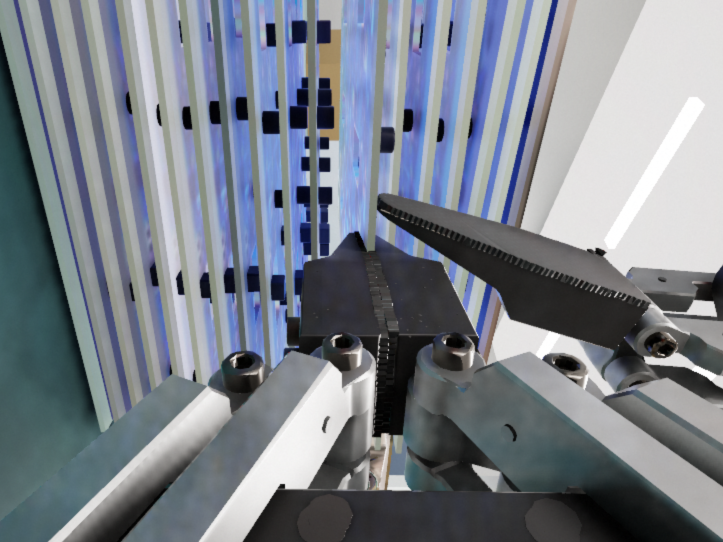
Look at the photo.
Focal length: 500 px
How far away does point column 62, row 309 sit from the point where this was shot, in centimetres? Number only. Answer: 13.2
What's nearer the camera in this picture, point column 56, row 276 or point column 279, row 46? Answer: point column 279, row 46
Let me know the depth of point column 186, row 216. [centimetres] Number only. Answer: 12.4
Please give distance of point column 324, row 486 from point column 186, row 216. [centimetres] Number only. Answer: 8.1
